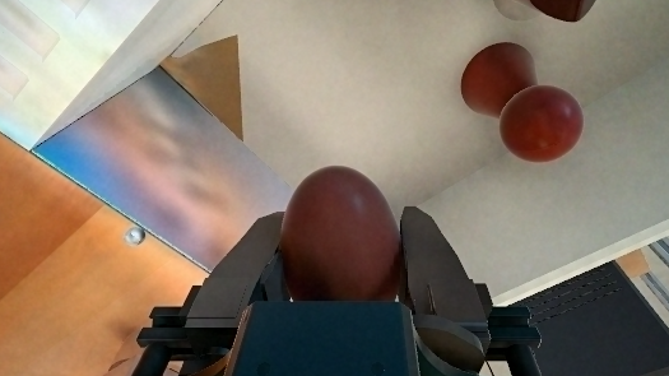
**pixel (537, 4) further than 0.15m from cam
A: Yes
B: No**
B: No

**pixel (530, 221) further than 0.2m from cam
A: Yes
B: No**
B: No

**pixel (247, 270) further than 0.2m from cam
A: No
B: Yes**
A: No

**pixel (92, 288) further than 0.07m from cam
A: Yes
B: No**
A: Yes

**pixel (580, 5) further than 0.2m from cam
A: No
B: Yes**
A: No

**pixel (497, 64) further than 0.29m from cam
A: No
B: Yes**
A: No

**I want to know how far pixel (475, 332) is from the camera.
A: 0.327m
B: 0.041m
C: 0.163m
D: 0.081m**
D: 0.081m

